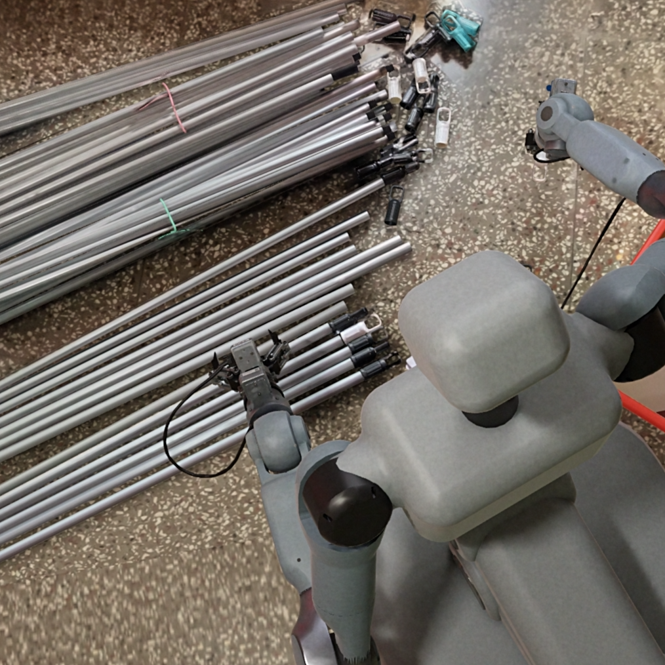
(1) Distance from camera: which is greater, the capped gray pole at (40, 536) or the point at (516, 571)?
Solution: the capped gray pole at (40, 536)
(2) Estimate depth: the point at (626, 505). I need it in feet.
Solution: approximately 6.2 feet
(3) Estimate the camera's range to the point at (530, 514). I need it in feet.
Solution: approximately 5.6 feet
(4) Is the point at (615, 547) less than 3 feet away from where the picture was taken? True or false?
Solution: false
(5) Which has the larger depth value, the point at (296, 288) or the point at (655, 658)?
Solution: the point at (296, 288)
(6) What's the length of the vector from the capped gray pole at (40, 536) to the point at (516, 571), in feet?
Solution: approximately 3.2 feet
